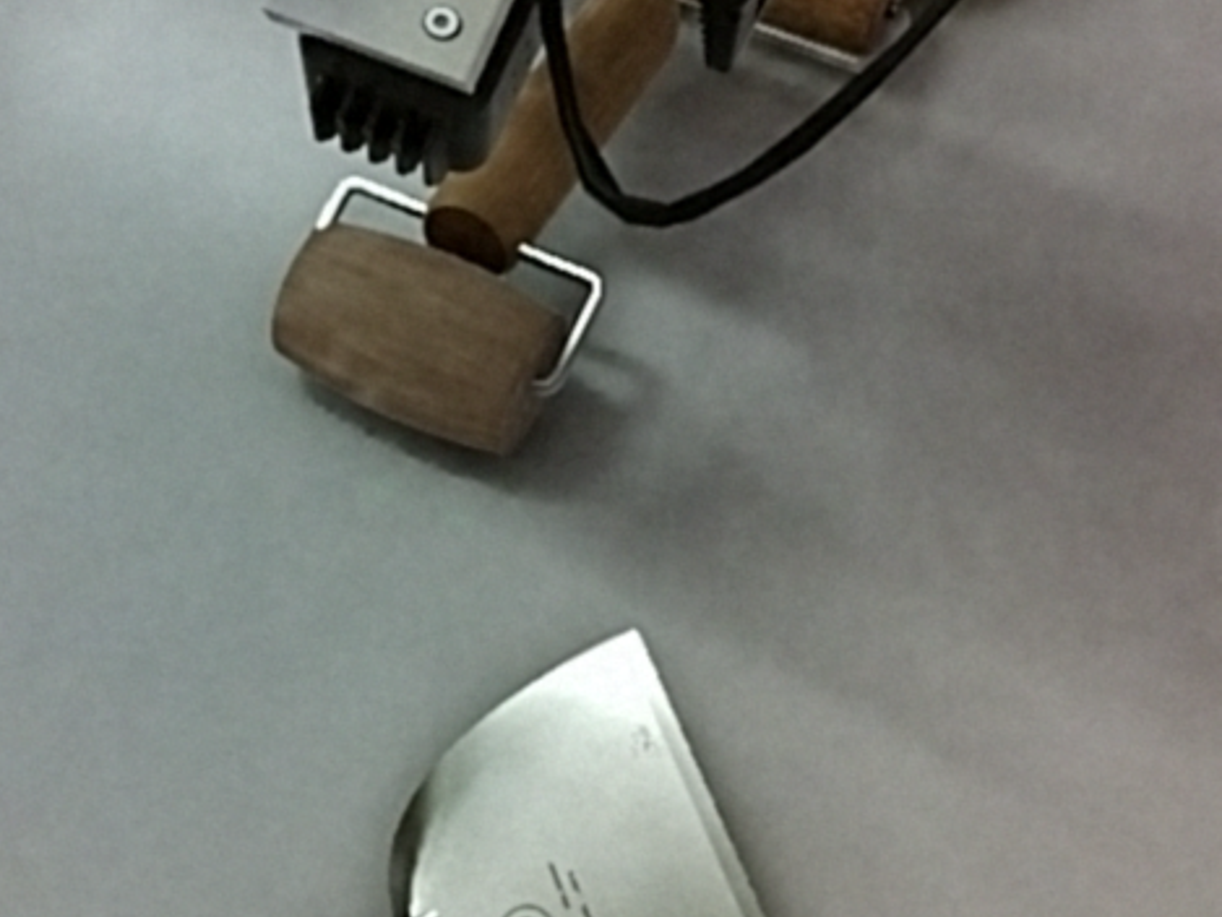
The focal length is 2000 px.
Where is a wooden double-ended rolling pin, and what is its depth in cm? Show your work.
Position in the image: (366, 287)
Edges: (362, 177), (598, 314)
Size in the image = sqrt((598 - 362)**2 + (314 - 177)**2) = 273 px
Real size ~ 6.3 cm
Depth = focal length * real size / size in the image = 2000 * 6.3 / 273 = 46.2 cm
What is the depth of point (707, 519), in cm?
42.9
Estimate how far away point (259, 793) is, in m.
0.394
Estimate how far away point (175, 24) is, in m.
0.519
